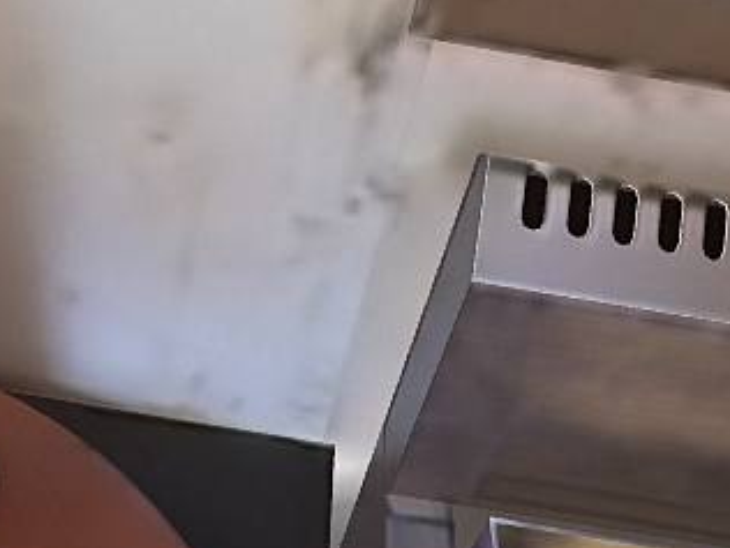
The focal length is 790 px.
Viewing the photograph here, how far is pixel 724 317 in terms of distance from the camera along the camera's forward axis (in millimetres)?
274

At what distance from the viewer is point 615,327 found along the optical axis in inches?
10.82

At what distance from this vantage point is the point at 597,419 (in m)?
0.30

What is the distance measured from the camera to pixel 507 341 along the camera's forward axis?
0.28 metres

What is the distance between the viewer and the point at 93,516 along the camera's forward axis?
1.222ft

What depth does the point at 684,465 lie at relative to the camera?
31.7 centimetres

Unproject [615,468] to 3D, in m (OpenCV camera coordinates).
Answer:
(0.097, 0.078, 0.318)

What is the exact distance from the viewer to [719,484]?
32.3 centimetres

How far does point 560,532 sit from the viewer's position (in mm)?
286

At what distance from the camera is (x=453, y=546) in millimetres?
317
